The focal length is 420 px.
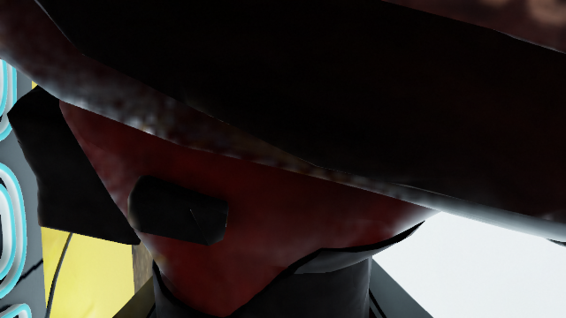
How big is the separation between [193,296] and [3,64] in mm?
388

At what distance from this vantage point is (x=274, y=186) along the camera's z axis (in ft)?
0.134

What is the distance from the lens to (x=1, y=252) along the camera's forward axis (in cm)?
35.7

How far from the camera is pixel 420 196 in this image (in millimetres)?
37

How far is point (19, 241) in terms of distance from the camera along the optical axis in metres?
0.376

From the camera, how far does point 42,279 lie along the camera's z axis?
0.420 m

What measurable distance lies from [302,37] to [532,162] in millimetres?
18

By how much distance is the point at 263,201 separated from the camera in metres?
0.043

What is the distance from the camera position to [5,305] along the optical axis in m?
0.359

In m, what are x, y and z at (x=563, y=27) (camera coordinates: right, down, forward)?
(0.015, -0.007, 0.022)

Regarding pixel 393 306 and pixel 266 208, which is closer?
pixel 266 208

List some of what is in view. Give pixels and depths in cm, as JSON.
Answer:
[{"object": "soldering iron cable", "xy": [47, 315], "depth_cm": 37.1}]

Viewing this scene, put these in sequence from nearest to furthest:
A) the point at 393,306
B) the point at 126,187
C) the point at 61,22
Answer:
the point at 61,22 → the point at 126,187 → the point at 393,306

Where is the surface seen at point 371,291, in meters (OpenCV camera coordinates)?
(0.017, 0.025, 0.081)

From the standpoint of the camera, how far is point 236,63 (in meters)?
0.026

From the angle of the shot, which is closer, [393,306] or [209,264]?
[209,264]

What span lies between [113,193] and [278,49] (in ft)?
0.112
